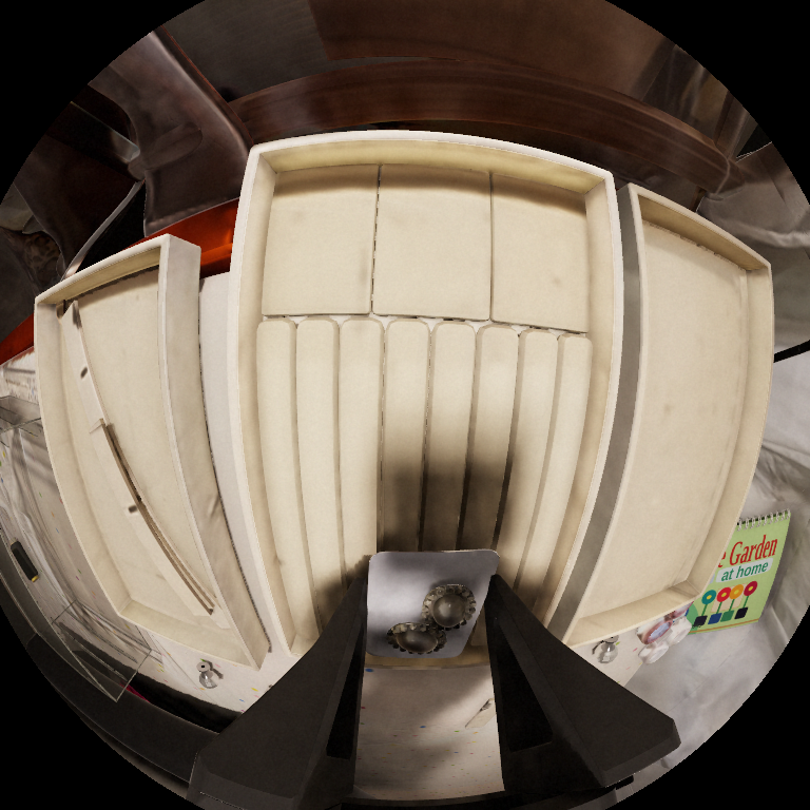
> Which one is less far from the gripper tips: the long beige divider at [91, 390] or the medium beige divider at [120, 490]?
The medium beige divider
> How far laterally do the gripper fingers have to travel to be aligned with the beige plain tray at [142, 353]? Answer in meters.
Left: 0.126 metres
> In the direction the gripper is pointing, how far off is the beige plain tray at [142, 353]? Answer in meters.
0.045 metres
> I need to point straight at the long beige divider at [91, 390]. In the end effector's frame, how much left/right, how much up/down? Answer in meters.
Left: 0.173 metres, then up: 0.059 metres
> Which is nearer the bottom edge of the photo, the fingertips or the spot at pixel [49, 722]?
The spot at pixel [49, 722]
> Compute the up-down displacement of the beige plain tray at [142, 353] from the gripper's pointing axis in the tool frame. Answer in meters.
Up: 0.073 metres
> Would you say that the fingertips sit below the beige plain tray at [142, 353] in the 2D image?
Yes
